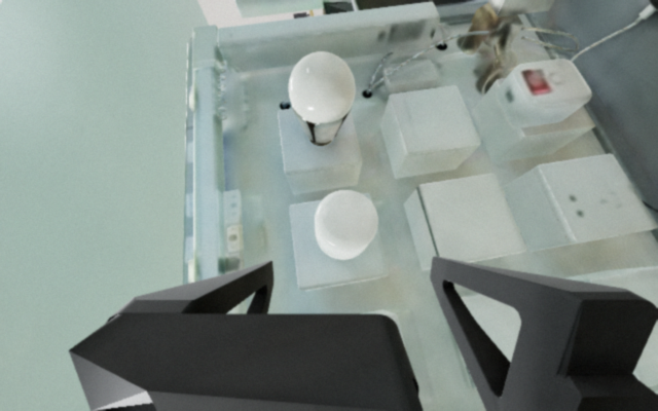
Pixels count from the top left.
What's the depth of the white wall outlet at x=577, y=196 in this frame?
A) 258 mm B) 389 mm C) 588 mm
=> A)
Report the depth value at the surface at x=531, y=313.
A) 73 mm B) 49 mm
=> A)
Pick the nearer of the light bulb at x=330, y=90 and the surface at x=643, y=318.
A) the surface at x=643, y=318 B) the light bulb at x=330, y=90
=> A)
Okay, the surface at x=519, y=295 versus the surface at x=332, y=164: which one's closer to the camera?
A) the surface at x=332, y=164 B) the surface at x=519, y=295
=> B)
